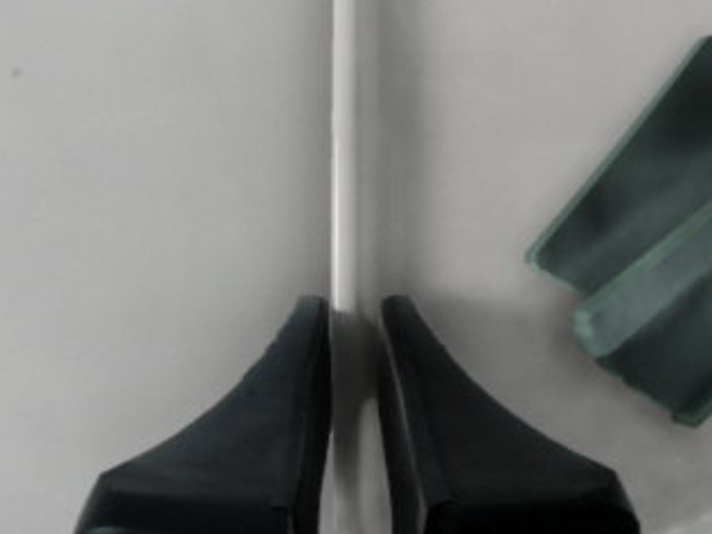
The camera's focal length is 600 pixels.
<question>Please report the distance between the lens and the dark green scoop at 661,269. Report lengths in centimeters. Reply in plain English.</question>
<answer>The dark green scoop at 661,269 is at a depth of 13.6 centimeters.</answer>
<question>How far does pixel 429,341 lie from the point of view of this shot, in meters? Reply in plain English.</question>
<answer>The distance between the lens and pixel 429,341 is 0.098 meters.</answer>
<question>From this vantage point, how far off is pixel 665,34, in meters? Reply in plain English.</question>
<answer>Pixel 665,34 appears at a camera distance of 0.154 meters.</answer>
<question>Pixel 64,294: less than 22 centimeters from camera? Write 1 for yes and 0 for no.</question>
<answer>1</answer>
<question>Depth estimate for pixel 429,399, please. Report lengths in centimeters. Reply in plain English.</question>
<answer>The range from the camera to pixel 429,399 is 8.1 centimeters.</answer>
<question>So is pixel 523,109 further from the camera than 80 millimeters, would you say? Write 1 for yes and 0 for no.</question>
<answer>1</answer>
